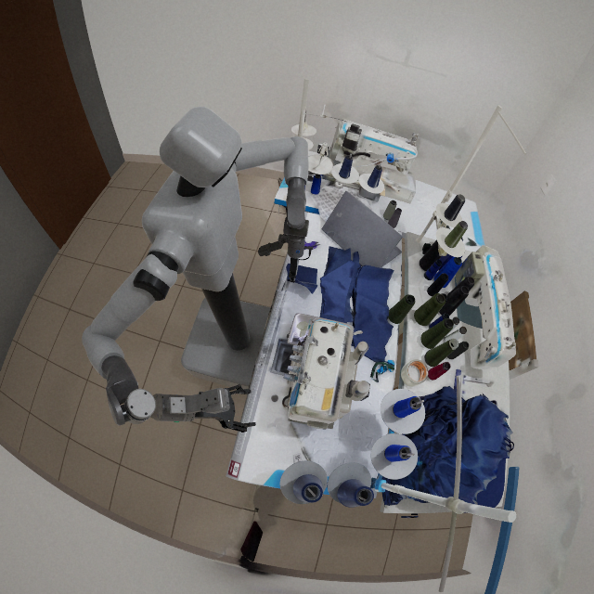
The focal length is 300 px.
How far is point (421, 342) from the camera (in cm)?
109.8
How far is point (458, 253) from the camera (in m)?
0.988
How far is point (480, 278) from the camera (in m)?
1.096
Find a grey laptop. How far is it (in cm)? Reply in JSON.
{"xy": [354, 224], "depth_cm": 126.4}
